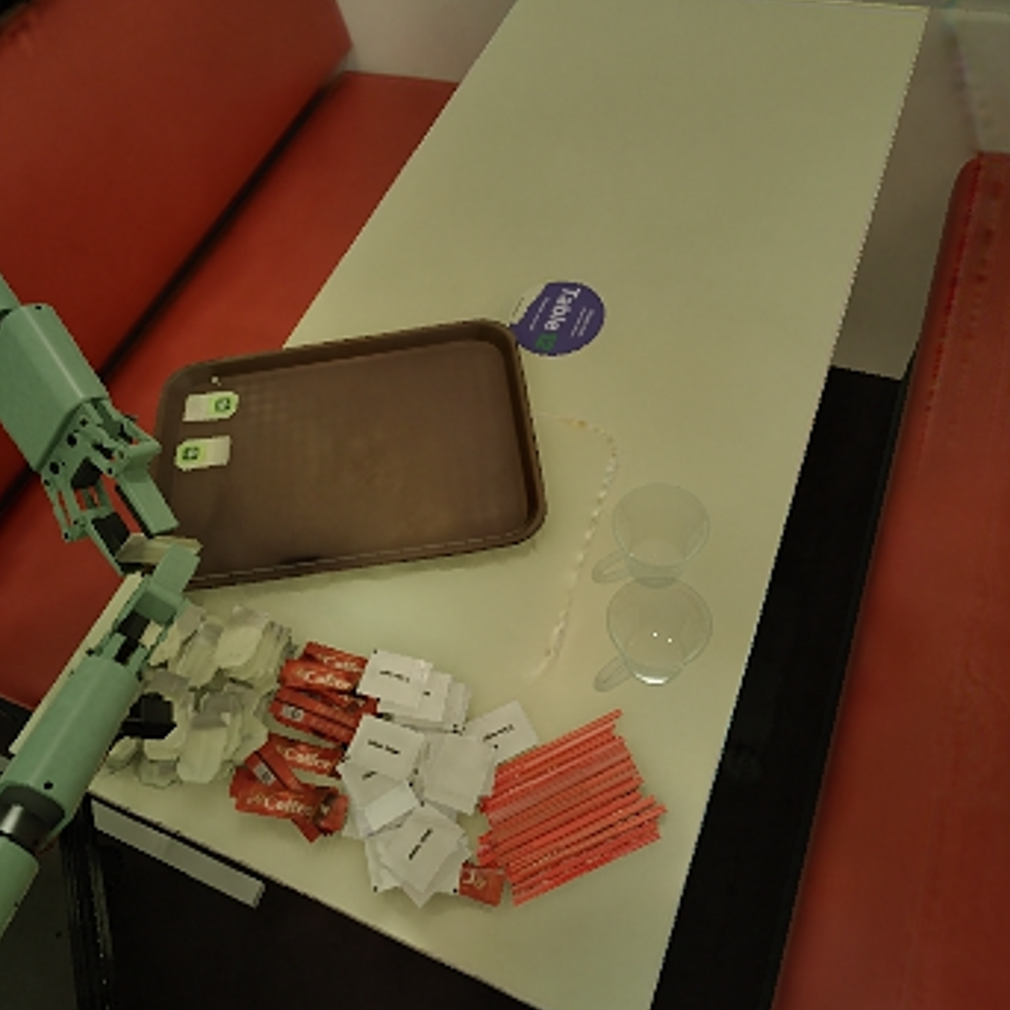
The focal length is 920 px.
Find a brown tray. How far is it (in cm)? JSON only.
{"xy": [298, 481], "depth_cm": 98.4}
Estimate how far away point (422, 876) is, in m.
0.712
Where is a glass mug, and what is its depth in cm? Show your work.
Location: (661, 643)
Edge pixels: (652, 577), (652, 686)
Span in pixels = 686 − 577 = 109 px
Actual span ≈ 9.2 cm
Distance from the camera = focal length × actual span / span in pixels = 920 × 9.2 / 109 = 77.7 cm
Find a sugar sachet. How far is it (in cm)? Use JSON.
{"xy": [516, 731], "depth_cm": 79.6}
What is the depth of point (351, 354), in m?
1.068
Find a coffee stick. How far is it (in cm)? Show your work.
Location: (301, 811)
Edge pixels: (239, 793), (343, 813)
Span in pixels = √((343 − 239)² + (813 − 793)²) = 106 px
Actual span ≈ 9.3 cm
Distance from the camera = focal length × actual span / span in pixels = 920 × 9.3 / 106 = 80.7 cm
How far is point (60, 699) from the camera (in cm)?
54.9
